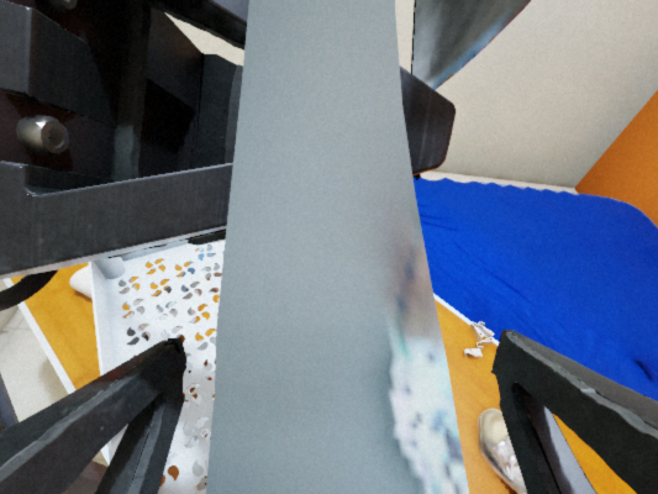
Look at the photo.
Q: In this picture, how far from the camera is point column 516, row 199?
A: Around 1662 millimetres.
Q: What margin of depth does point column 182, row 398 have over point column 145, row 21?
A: Around 33 millimetres.
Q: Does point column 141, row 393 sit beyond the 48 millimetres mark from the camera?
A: Yep.
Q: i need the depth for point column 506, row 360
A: Around 87 millimetres.
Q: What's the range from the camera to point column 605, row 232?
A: Around 1563 millimetres.
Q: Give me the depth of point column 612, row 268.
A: Around 1409 millimetres.
